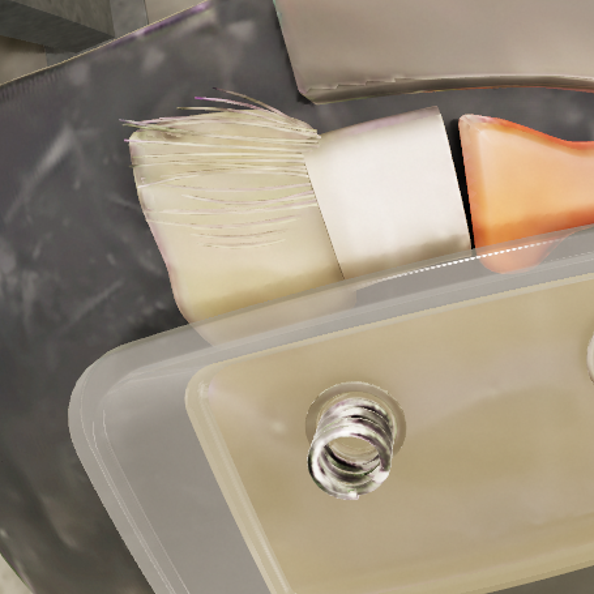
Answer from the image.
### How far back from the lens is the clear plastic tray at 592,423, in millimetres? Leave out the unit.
122

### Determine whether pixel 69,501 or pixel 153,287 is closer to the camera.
pixel 153,287

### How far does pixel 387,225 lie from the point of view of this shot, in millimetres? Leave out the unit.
116

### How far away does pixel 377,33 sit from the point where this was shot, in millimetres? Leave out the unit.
101

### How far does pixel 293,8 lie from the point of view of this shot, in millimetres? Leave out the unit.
101

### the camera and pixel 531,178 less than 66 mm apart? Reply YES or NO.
NO.

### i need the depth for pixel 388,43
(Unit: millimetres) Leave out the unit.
101

